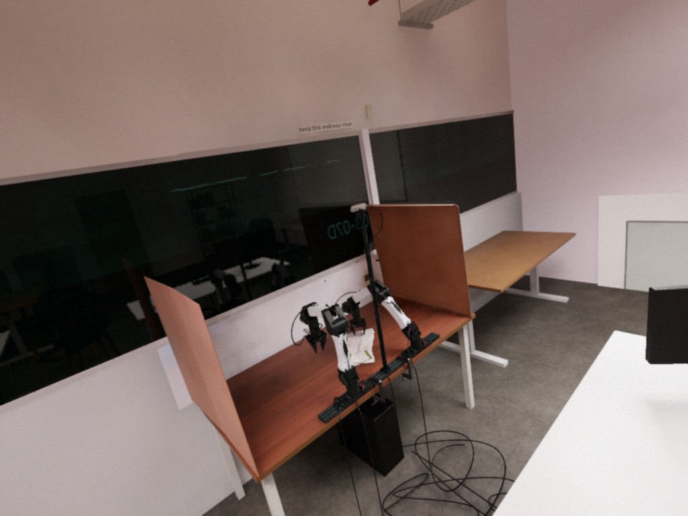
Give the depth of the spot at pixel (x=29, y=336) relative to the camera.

The spot at pixel (x=29, y=336) sits about 158 cm away.

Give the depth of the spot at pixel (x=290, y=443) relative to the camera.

The spot at pixel (x=290, y=443) sits about 155 cm away.

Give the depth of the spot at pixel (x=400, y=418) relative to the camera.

The spot at pixel (x=400, y=418) sits about 259 cm away.

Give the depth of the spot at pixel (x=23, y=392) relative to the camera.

The spot at pixel (x=23, y=392) sits about 158 cm away.

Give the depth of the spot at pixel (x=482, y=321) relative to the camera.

The spot at pixel (x=482, y=321) sits about 370 cm away.

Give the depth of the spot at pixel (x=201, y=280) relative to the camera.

The spot at pixel (x=201, y=280) sits about 204 cm away.

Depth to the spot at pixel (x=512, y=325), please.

The depth is 351 cm.

